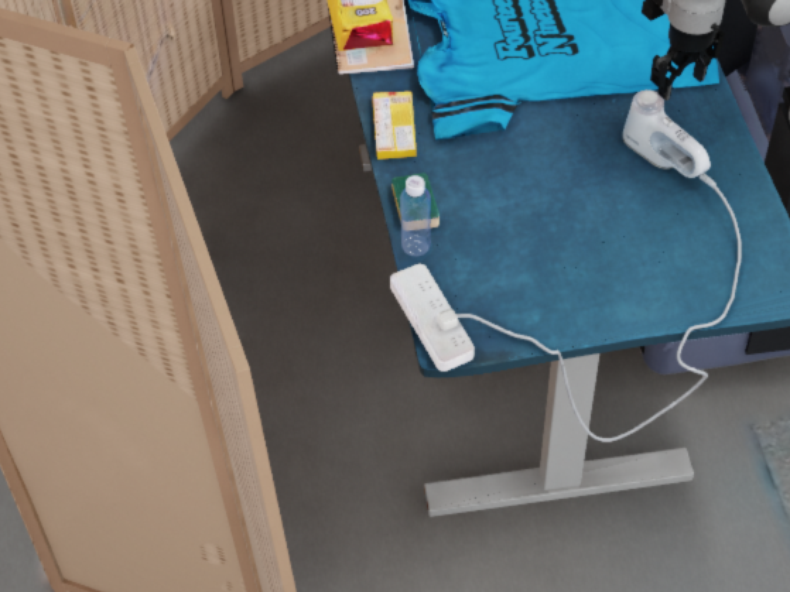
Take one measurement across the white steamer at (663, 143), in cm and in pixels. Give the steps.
Actual size ≈ 17.0 cm
Endpoints: (631, 106), (691, 177)
Apparent size = √((691 - 631)² + (177 - 106)²) = 93 px
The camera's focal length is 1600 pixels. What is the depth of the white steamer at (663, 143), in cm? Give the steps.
Distance = focal length × actual size / apparent size = 1600 × 17.0 / 93 = 292.5 cm
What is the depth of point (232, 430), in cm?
219.0
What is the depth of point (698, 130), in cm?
297.4
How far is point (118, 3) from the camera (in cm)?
360.3
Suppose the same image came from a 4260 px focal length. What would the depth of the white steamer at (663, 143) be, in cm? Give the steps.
Distance = focal length × actual size / apparent size = 4260 × 17.0 / 93 = 778.7 cm
